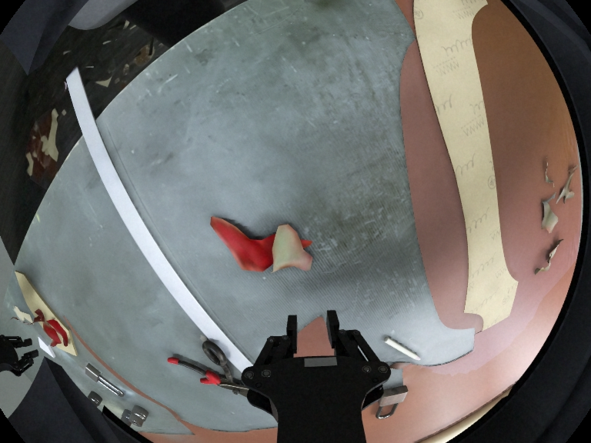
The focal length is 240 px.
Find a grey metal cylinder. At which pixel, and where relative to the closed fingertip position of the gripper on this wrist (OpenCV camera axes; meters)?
(138, 420), offset (-0.370, 0.368, 0.136)

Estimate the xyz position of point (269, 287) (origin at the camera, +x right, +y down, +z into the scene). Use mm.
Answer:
(-28, 71, 253)

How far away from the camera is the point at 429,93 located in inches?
7.59

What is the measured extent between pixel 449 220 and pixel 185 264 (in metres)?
0.299

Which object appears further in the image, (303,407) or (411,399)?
(411,399)

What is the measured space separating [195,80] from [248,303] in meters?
0.243

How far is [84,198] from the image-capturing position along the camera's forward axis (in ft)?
0.727

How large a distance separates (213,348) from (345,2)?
41.6 centimetres

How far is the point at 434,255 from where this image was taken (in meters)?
0.243

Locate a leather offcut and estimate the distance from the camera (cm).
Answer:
(291, 241), 22.9 cm

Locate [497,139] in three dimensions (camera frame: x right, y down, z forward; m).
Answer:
(0.238, -0.096, 0.202)

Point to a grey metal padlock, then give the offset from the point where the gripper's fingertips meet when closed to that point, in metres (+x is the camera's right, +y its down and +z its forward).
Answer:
[402,391], offset (0.163, 0.199, 0.112)

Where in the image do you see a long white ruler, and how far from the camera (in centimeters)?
(146, 238), 23.3 centimeters

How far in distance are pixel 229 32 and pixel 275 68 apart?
0.063 m

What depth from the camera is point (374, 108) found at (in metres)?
0.199

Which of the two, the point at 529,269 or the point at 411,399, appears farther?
the point at 411,399

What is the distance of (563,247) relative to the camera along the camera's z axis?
247mm

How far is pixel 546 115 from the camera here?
18.5cm

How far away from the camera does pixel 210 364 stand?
29.5 centimetres

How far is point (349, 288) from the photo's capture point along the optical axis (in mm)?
254

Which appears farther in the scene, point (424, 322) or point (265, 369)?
point (424, 322)
